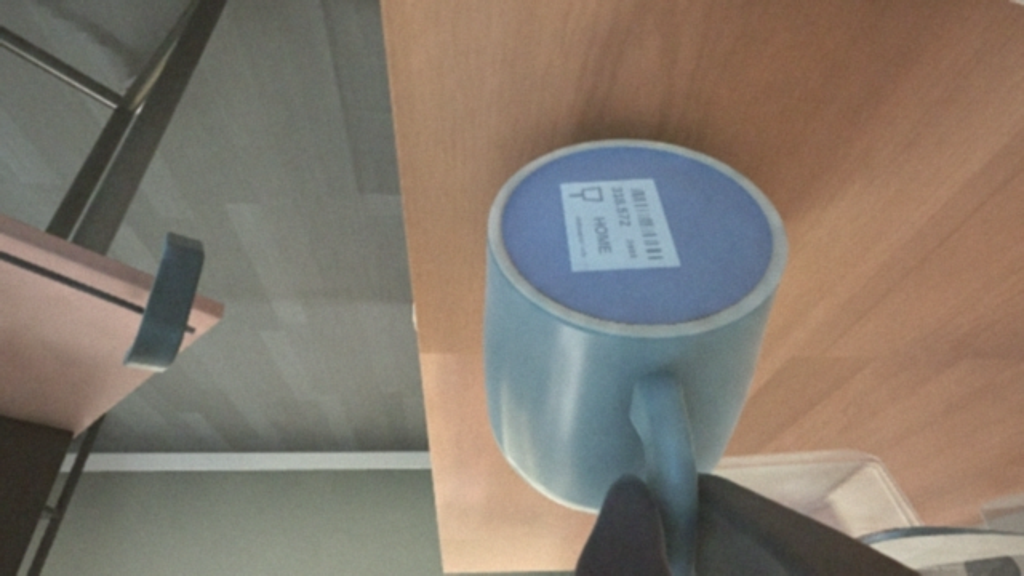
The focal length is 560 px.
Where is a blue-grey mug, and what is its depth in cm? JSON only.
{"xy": [687, 287], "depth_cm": 13.0}
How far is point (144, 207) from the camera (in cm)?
146.6
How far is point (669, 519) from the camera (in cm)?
11.7
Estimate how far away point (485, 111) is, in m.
0.170
